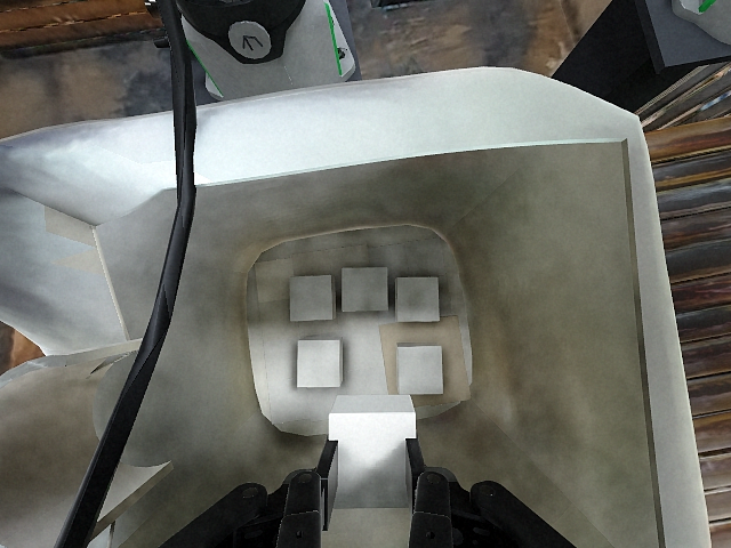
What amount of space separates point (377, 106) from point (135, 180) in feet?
0.274

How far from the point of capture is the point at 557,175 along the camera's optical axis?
0.474ft

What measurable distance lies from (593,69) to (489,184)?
1.766 ft

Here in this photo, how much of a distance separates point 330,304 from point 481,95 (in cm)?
24.1

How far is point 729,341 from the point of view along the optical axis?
0.889 feet

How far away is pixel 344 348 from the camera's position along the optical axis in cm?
31.8

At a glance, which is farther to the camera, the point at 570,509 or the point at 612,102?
the point at 612,102

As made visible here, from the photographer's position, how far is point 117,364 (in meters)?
0.171

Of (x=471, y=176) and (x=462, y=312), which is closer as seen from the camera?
(x=471, y=176)

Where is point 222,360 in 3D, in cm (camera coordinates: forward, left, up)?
(28.0, 13.8, -8.4)

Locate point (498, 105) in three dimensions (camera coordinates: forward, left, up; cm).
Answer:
(8.2, -4.1, 5.1)

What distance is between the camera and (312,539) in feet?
0.250

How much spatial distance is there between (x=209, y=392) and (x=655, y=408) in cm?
29.0

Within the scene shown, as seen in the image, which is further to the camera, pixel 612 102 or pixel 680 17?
pixel 612 102

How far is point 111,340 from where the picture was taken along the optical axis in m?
0.125

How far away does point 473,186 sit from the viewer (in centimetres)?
21.9

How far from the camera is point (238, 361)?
309 millimetres
